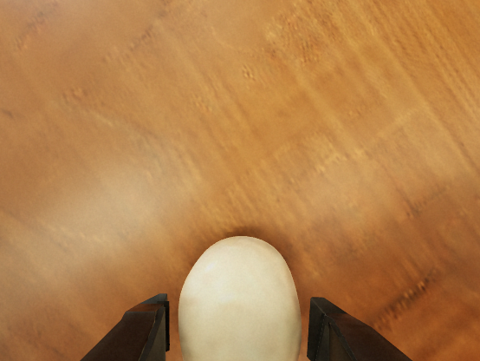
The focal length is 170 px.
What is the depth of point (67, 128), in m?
0.082
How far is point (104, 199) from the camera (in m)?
0.082
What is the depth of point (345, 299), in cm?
8.0
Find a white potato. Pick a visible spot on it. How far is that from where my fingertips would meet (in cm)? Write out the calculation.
Where the fingertips would meet: pixel (239, 314), depth ≈ 6.3 cm
White potato: pixel (255, 338), depth ≈ 4.8 cm
Forward = object depth - fingertip depth = 4.8 - 6.3 = -1.5 cm
Right of the fingertips ≈ 0.3 cm
Down from the fingertips ≈ -0.5 cm
Distance = √(forward² + right² + down²) = √((-1.5)² + 0.3² + (-0.5)²) = 1.6 cm
